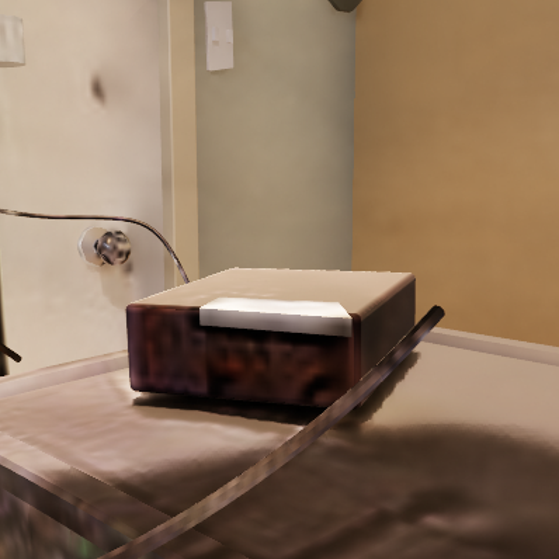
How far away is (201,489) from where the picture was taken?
28.6cm

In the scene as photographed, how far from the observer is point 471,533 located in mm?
250

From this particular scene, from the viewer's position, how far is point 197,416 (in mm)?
366

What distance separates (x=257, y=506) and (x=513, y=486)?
92 mm

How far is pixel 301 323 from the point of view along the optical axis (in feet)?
1.108

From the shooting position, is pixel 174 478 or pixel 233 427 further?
pixel 233 427

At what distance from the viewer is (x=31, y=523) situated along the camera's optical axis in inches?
12.72

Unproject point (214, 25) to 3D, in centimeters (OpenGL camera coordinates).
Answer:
(-11.5, 44.3, -139.7)

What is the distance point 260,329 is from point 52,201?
0.926m

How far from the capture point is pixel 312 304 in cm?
36.5

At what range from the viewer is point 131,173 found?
51.60 inches

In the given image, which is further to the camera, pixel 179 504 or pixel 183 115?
pixel 183 115

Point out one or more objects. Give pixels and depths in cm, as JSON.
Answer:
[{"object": "small rectangular box", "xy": [176, 343], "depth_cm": 37.1}]

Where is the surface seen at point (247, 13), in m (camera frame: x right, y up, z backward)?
(-0.058, 0.488, -1.469)

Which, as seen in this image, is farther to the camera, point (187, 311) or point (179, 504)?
point (187, 311)

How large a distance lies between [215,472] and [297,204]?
1350 mm

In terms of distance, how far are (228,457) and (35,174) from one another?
94.9 centimetres

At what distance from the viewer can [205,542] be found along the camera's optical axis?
0.234 m
